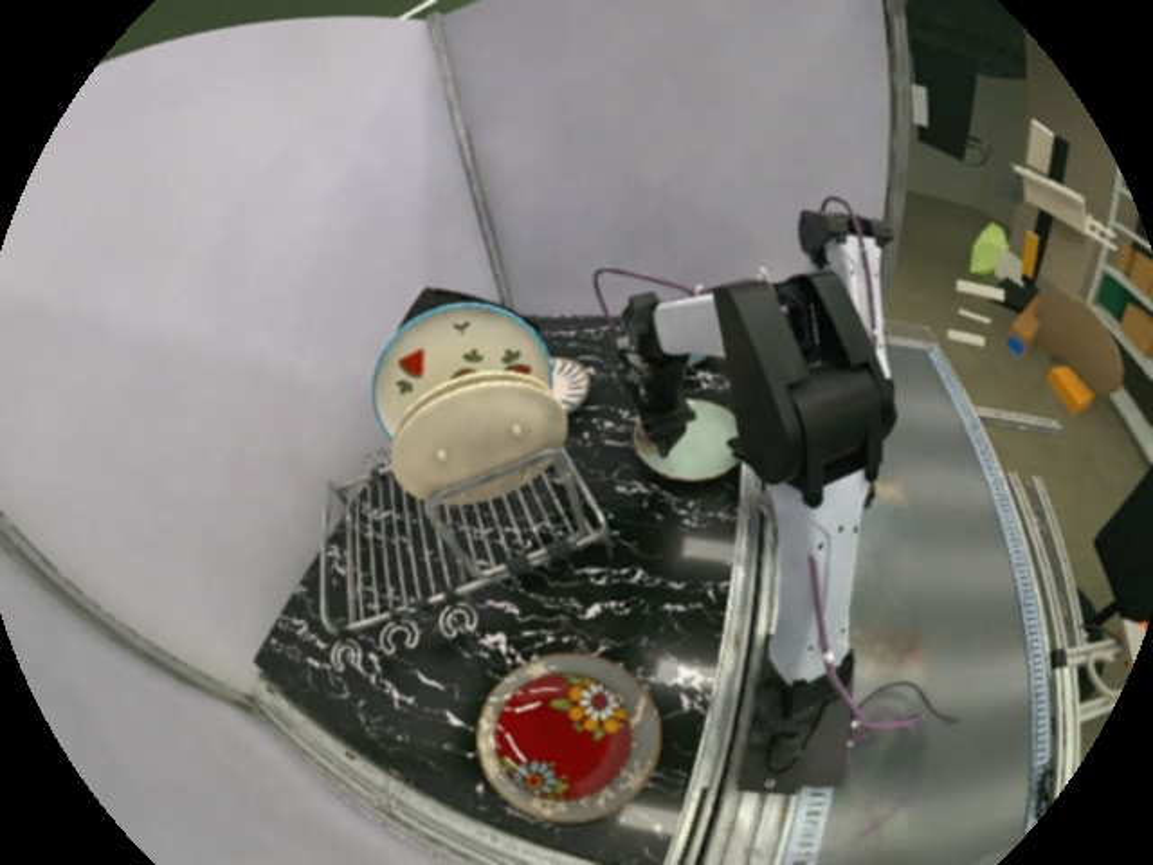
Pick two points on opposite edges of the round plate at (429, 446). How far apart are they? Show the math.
Physical span ≈ 16.7 cm
Edges: (391, 463), (558, 400)
Apparent span = sqrt((558 - 391)^2 + (463 - 400)^2) = 178 px
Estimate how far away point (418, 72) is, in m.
0.68
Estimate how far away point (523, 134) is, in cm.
84.9
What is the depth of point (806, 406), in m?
0.21
